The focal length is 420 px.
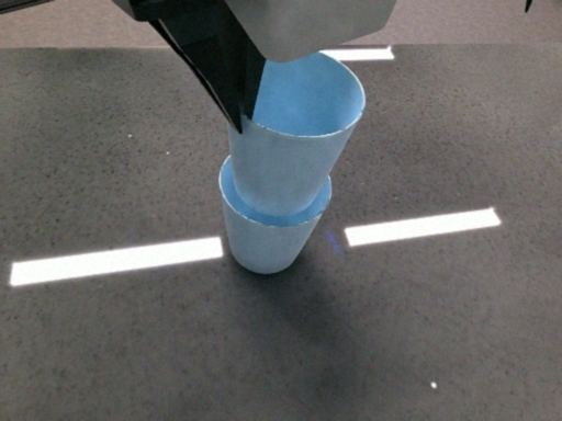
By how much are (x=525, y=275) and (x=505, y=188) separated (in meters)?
0.105

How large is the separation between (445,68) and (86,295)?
506 mm

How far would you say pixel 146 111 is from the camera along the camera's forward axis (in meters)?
0.434

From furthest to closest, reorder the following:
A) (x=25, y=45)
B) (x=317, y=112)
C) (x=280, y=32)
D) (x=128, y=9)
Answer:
(x=25, y=45) > (x=317, y=112) > (x=128, y=9) > (x=280, y=32)

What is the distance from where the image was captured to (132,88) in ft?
1.484

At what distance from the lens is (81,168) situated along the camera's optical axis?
0.380 meters

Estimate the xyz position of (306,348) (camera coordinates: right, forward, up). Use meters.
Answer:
(0.019, 0.309, -0.102)

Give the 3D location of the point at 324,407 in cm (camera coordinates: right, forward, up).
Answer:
(3.0, 28.7, -13.5)

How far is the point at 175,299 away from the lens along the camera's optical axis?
1.043 ft

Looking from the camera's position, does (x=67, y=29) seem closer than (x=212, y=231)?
No

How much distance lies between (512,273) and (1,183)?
0.455 m

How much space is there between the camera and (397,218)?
1.291 feet

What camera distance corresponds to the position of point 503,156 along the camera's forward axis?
46.6 cm

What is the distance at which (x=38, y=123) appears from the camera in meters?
0.405

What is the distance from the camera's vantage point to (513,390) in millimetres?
311

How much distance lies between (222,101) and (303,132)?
10.5 cm

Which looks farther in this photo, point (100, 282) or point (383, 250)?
point (383, 250)

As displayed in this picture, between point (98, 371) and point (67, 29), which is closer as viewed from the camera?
point (98, 371)

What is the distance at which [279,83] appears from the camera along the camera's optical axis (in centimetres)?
26.8

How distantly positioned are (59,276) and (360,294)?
9.26 inches

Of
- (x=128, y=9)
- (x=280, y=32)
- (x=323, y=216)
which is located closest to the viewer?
(x=280, y=32)

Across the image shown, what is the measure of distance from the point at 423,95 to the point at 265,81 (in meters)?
0.317

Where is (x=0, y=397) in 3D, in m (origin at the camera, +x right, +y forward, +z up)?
(-0.178, 0.265, -0.119)
